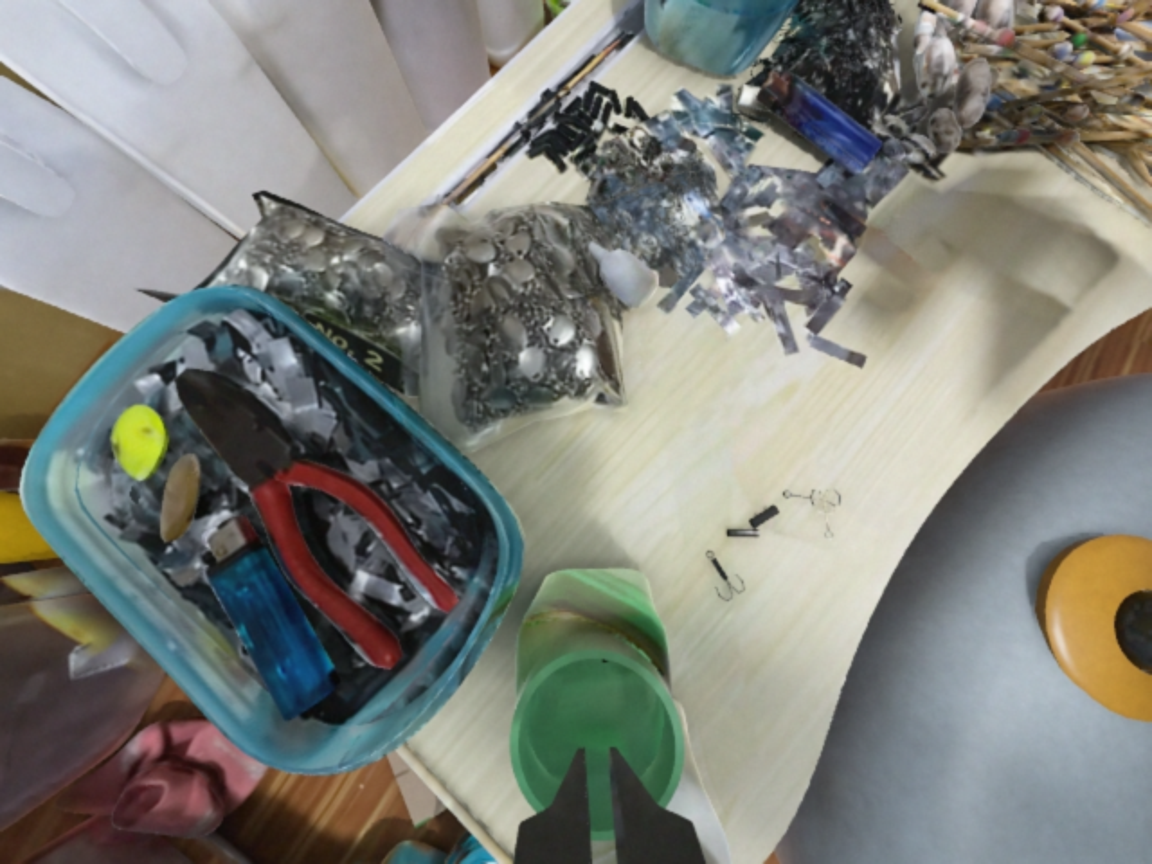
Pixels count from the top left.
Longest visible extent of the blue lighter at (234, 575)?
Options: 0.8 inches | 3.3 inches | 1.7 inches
3.3 inches

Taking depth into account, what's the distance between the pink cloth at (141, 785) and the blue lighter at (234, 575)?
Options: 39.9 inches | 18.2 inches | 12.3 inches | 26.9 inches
18.2 inches

